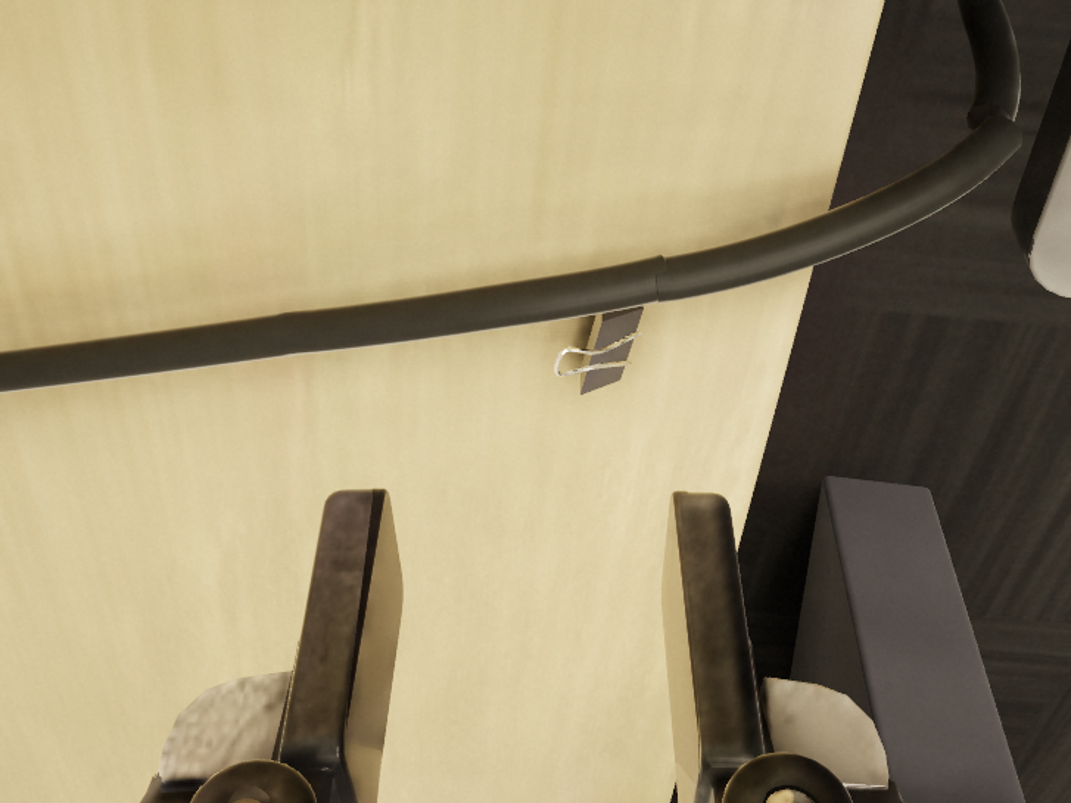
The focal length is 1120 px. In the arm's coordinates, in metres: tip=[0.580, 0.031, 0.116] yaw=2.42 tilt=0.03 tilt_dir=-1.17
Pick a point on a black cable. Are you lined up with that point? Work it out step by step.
Black cable: at (762, 258)
Where the gripper would land: (554, 188)
Error right in the image ≈ 0.036 m
Error up in the image ≈ -0.003 m
Image right, in the arm's axes = (cos(yaw), sin(yaw)) = (cos(2.42), sin(2.42)) = (-0.751, 0.661)
Image up, in the arm's axes = (-sin(yaw), cos(yaw)) = (-0.661, -0.751)
Move = error right · image right + error up · image up = 0.036 · (-0.751, 0.661) + (-0.003) · (-0.661, -0.751) = (-0.025, 0.026) m
Goal = tip + move = (0.580, 0.031) + (-0.025, 0.026) = (0.555, 0.057) m
Distance to move = √((-0.025)² + 0.026²) = 0.036 m
Lined up (within 0.02 m)? 0.036 ≥ 0.02, so no
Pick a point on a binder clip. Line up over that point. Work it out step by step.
Binder clip: at (609, 349)
Where the gripper would land: (554, 188)
Error right in the image ≈ 0.010 m
Error up in the image ≈ -0.031 m
Image right, in the arm's axes = (cos(yaw), sin(yaw)) = (cos(2.42), sin(2.42)) = (-0.751, 0.661)
Image up, in the arm's axes = (-sin(yaw), cos(yaw)) = (-0.661, -0.751)
Move = error right · image right + error up · image up = 0.010 · (-0.751, 0.661) + (-0.031) · (-0.661, -0.751) = (0.013, 0.030) m
Goal = tip + move = (0.580, 0.031) + (0.013, 0.030) = (0.593, 0.061) m
Distance to move = √(0.013² + 0.030²) = 0.033 m
Lined up before moving (within 0.02 m)? 0.033 ≥ 0.02, so no
